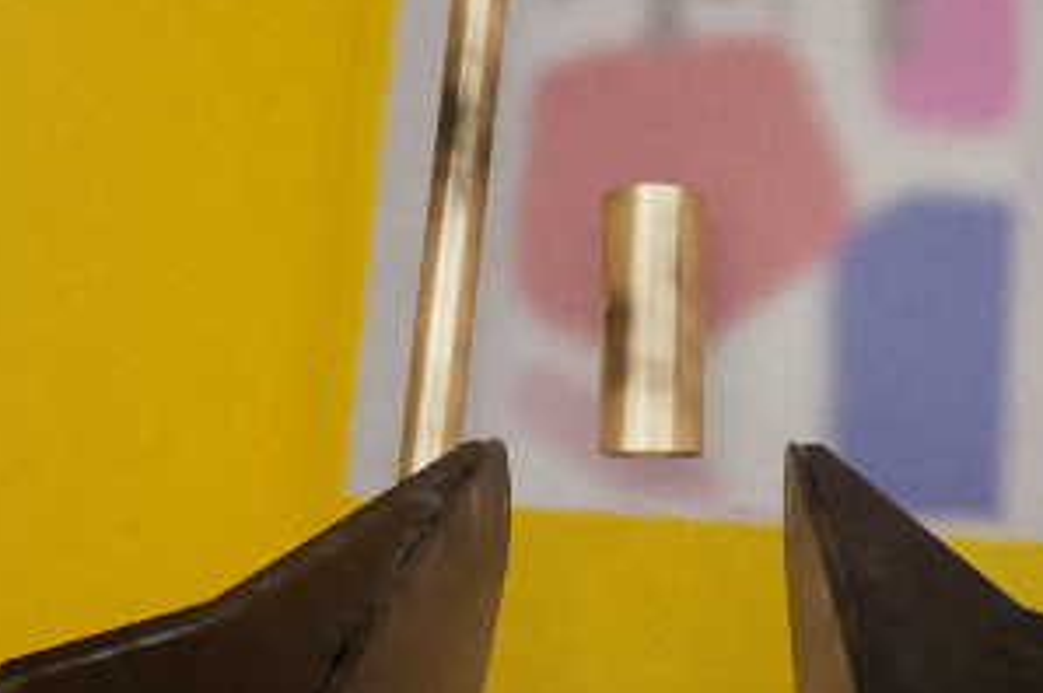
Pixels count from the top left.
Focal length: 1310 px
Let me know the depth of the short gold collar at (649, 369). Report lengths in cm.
10.0 cm
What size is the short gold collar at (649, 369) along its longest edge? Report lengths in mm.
21 mm
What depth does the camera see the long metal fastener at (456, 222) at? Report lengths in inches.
4.3 in
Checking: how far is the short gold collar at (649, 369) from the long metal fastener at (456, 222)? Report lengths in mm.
22 mm
